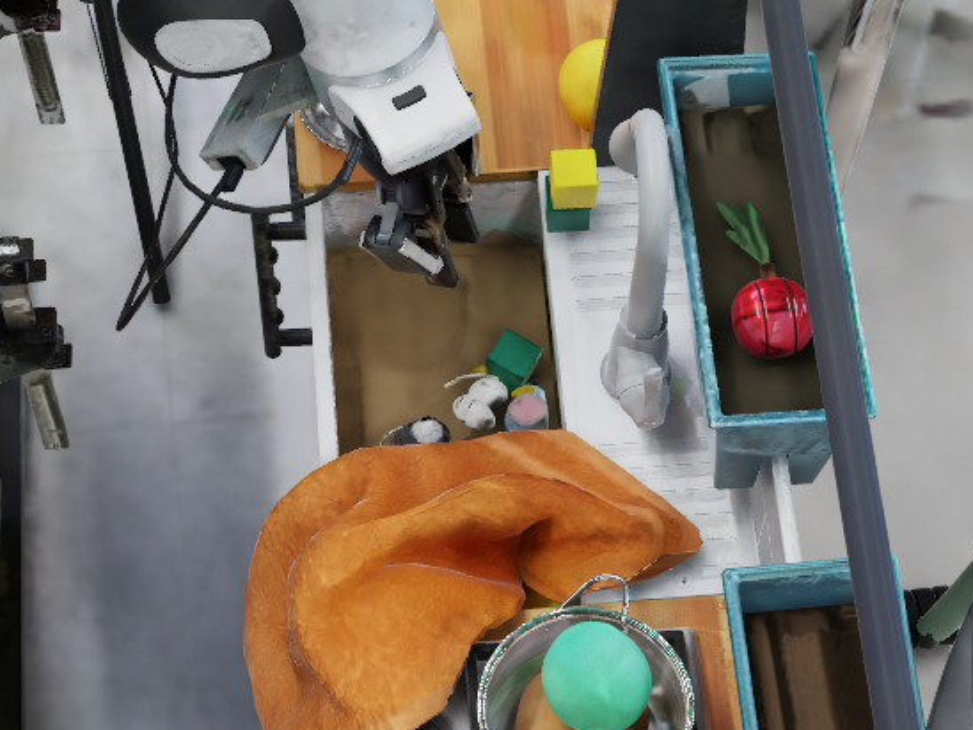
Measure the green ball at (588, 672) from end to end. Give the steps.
True size ≈ 6.4 cm
Endpoints: (555, 639), (635, 719)
Apparent size = √((635 - 555)² + (719 - 639)²) = 113 px
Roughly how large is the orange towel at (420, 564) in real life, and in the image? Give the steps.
True size ≈ 26.9 cm
Endpoints: (248, 672), (600, 452)
Apparent size = √((600 - 248)² + (672 - 452)²) = 415 px
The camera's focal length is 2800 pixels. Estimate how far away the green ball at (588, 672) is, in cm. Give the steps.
Distance = focal length × true size / apparent size = 2800 × 6.4 / 113 = 158.6 cm
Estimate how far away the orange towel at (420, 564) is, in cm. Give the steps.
Distance = focal length × true size / apparent size = 2800 × 26.9 / 415 = 181.5 cm
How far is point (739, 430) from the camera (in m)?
1.673
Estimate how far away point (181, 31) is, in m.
1.632
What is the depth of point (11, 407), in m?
2.418
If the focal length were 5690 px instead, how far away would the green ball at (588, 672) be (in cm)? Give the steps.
Distance = focal length × true size / apparent size = 5690 × 6.4 / 113 = 322.3 cm
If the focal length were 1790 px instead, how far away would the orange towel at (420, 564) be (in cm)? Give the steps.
Distance = focal length × true size / apparent size = 1790 × 26.9 / 415 = 116.0 cm
